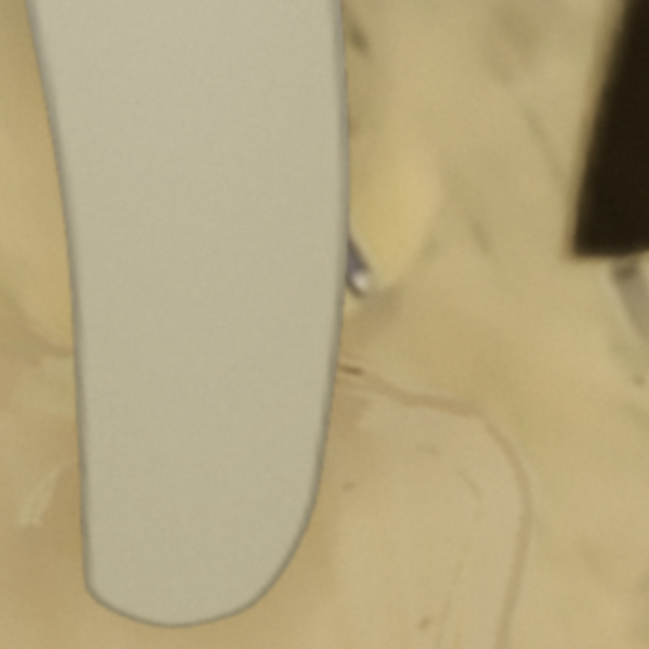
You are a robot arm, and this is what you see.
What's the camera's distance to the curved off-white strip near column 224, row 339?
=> 10.7 cm.
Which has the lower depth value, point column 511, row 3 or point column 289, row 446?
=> Point column 511, row 3.
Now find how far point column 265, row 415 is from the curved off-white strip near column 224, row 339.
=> 0.9 cm.
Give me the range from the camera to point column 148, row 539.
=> 12.0 cm.
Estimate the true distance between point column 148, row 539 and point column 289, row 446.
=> 1.7 cm.
